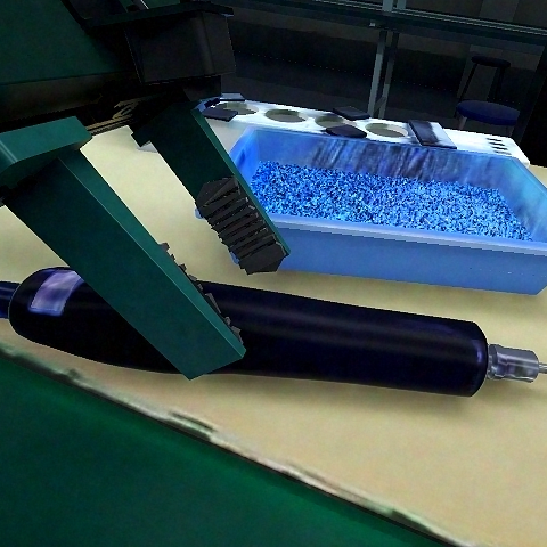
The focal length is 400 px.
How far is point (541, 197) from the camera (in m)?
0.277
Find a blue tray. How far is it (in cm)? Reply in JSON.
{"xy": [376, 156], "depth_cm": 32.8}
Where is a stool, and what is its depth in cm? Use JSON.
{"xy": [488, 115], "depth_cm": 181.0}
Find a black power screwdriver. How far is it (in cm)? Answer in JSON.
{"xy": [427, 349], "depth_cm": 16.7}
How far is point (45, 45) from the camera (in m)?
0.098
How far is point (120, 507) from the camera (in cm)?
14.2
